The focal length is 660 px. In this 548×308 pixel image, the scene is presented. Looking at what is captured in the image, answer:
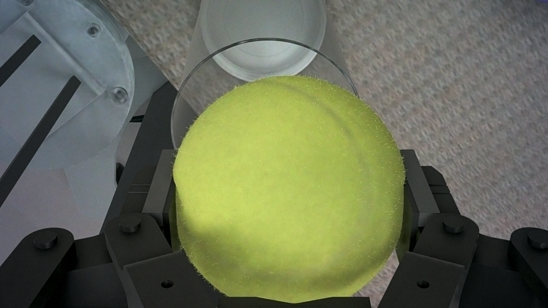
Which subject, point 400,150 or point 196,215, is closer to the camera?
point 196,215

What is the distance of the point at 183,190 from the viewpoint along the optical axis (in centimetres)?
16.9

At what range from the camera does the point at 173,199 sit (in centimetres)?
16.9

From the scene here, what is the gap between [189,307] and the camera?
12.2cm

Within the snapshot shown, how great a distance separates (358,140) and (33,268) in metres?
0.080

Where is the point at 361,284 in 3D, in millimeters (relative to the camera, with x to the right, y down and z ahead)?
(23, 34, 173)

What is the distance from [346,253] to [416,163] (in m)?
0.039

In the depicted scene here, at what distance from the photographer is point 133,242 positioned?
0.149m

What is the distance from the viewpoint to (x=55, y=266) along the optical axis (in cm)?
14.1

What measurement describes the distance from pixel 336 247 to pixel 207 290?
42.4 cm

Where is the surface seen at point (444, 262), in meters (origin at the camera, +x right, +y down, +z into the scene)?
(0.035, 0.022, 0.135)

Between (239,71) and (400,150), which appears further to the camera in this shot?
(239,71)

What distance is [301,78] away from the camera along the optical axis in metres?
0.177

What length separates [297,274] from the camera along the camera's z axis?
16.0 centimetres

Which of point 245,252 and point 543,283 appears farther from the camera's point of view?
point 245,252

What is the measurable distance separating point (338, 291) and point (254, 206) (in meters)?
0.033

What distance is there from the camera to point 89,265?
0.491ft
